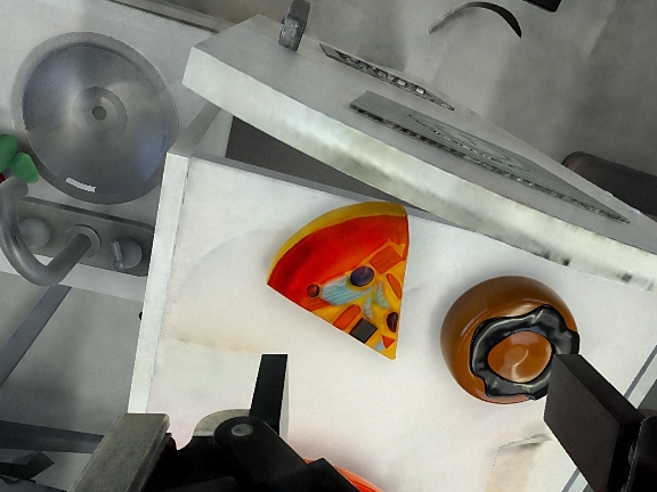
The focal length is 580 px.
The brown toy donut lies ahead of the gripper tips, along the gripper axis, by 75 mm.
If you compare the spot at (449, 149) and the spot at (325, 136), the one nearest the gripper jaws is the spot at (325, 136).
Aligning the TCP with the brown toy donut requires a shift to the right.
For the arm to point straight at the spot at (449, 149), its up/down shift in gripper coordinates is 55 mm up.
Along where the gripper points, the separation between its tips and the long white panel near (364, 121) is 77 mm.
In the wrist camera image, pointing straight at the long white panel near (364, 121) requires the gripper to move up.
